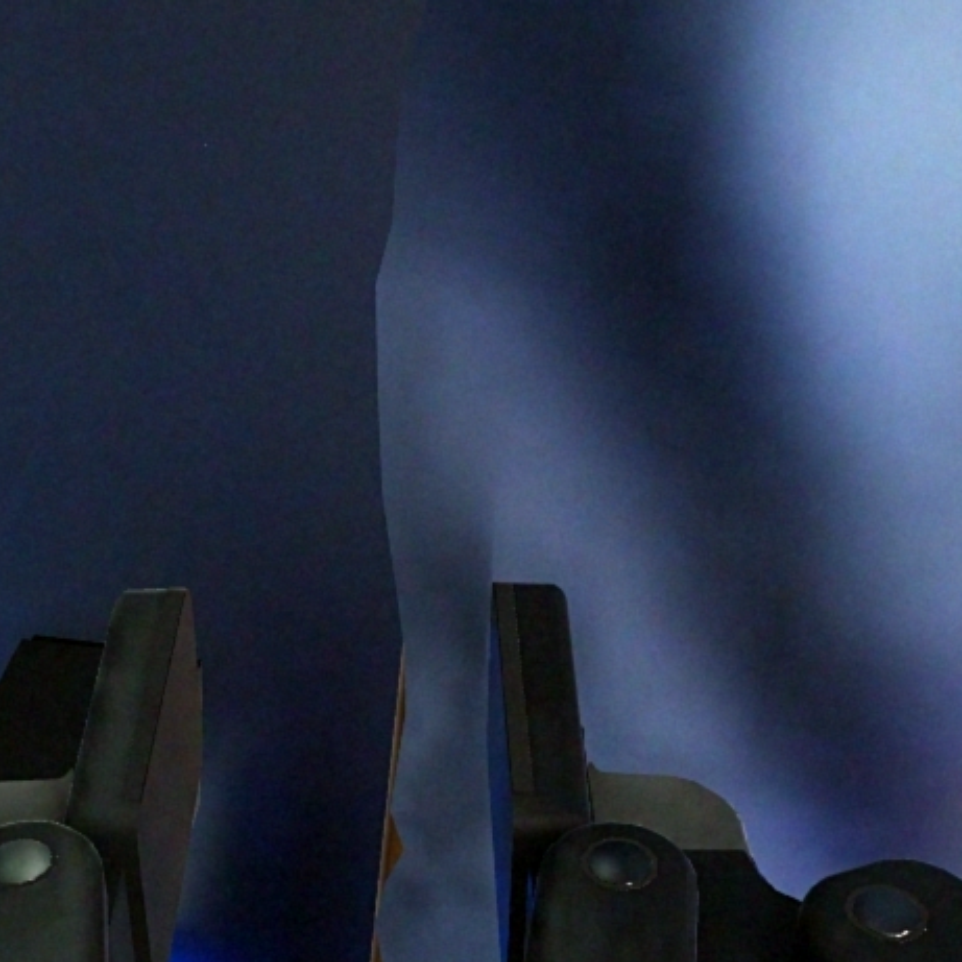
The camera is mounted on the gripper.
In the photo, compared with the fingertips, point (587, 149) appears higher.
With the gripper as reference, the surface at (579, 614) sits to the right.
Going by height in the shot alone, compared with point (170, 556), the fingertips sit lower.
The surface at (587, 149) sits 14.6 centimeters from the camera.
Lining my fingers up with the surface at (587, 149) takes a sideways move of 2.3 centimeters to the right.
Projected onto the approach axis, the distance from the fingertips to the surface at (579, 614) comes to 0.7 centimeters.
